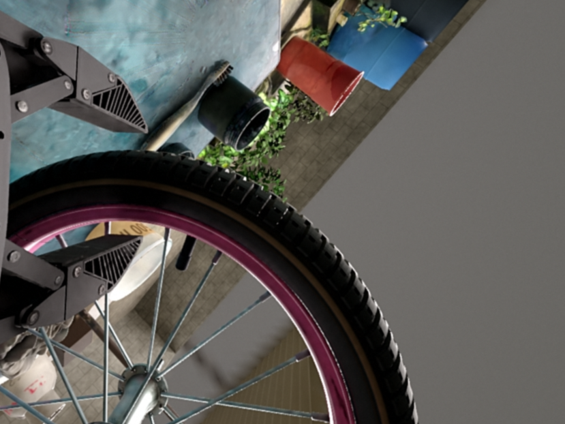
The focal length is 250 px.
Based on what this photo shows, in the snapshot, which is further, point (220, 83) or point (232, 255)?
point (220, 83)

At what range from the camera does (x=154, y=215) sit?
162mm

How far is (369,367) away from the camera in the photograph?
6.86 inches

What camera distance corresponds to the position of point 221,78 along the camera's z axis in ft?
1.027

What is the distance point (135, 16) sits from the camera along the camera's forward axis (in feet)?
0.540

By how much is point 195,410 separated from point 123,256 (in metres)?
0.112

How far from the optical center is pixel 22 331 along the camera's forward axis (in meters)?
0.083

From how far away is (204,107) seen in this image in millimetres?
330

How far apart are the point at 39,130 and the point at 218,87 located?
0.731 feet

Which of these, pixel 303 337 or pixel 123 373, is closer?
pixel 303 337

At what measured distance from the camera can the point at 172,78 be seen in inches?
9.85

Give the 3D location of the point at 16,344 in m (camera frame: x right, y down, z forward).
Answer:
(-0.400, 0.194, 0.326)

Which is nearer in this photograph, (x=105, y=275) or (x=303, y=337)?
(x=105, y=275)

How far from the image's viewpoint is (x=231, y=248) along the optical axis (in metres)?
0.169

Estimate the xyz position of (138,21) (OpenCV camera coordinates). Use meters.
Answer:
(-0.120, -0.158, 0.169)

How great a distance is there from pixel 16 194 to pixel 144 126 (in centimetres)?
10.5

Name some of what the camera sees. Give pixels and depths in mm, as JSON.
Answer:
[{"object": "pink rimmed bicycle wheel", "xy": [287, 262], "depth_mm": 165}, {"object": "beige toothbrush", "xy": [153, 138], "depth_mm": 283}, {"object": "dark green jar", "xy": [238, 119], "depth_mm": 330}]

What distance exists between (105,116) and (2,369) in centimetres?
50.3
